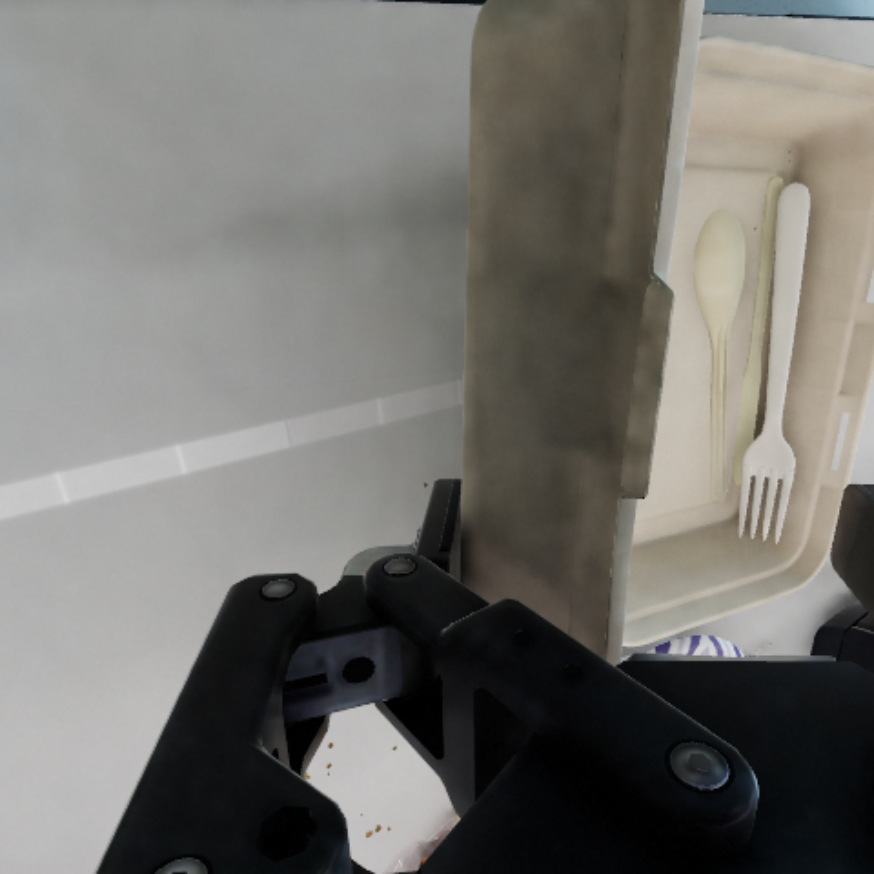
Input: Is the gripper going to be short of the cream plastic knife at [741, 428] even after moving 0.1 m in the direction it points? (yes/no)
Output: Yes.
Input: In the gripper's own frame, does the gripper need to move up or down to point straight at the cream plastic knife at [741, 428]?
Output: Down.
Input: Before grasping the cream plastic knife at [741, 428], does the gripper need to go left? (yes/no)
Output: No.
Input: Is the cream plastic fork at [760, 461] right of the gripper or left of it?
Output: Right.
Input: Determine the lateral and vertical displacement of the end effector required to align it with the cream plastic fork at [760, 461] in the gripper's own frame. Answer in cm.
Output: 9.3 cm to the right and 6.3 cm down.
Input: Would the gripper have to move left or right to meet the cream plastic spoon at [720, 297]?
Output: Right.
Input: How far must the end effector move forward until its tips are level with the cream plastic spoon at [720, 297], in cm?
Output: Approx. 16.2 cm.
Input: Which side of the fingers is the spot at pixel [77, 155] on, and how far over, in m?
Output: 0.152 m to the left.
